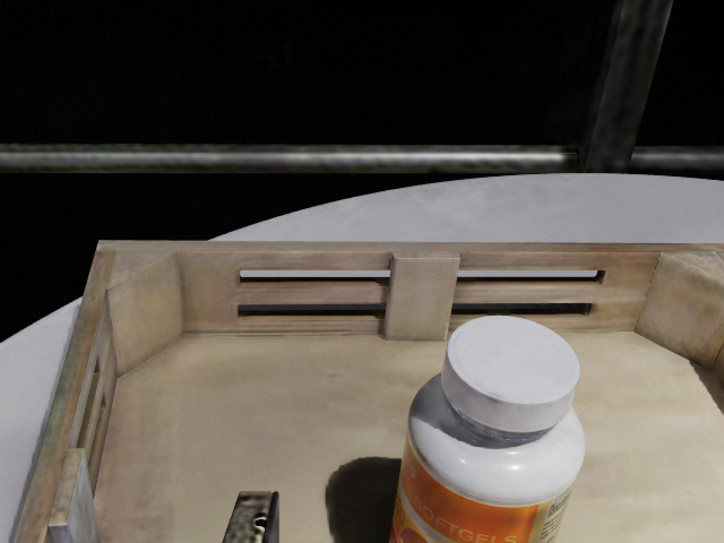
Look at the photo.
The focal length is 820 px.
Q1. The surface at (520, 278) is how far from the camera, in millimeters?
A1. Somewhere near 399 mm.

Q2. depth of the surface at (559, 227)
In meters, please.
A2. 0.503 m, roughly.

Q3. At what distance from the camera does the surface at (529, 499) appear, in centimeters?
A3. It's roughly 23.8 cm from the lens.

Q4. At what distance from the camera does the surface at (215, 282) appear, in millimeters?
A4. Close to 373 mm.

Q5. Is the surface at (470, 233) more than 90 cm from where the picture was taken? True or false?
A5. false

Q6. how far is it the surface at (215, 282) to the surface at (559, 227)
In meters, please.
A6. Straight line: 0.231 m.

